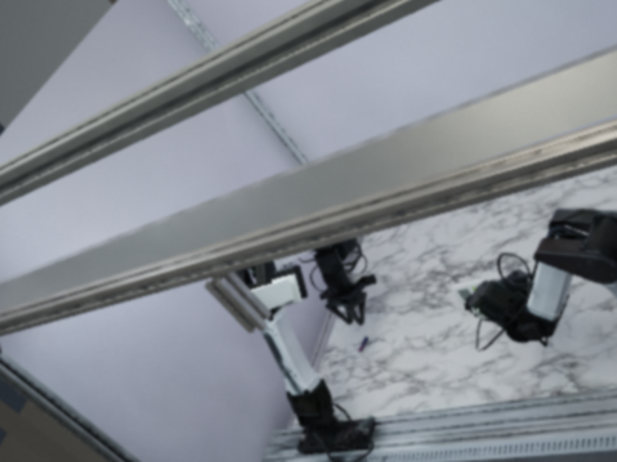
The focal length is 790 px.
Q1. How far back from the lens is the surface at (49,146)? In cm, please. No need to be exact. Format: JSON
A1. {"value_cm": 95}

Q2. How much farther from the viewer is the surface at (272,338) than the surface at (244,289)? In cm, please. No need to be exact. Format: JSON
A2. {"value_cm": 64}

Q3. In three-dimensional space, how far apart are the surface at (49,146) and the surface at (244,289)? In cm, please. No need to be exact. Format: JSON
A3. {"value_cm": 30}

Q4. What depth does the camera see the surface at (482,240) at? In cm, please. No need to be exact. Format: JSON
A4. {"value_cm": 198}

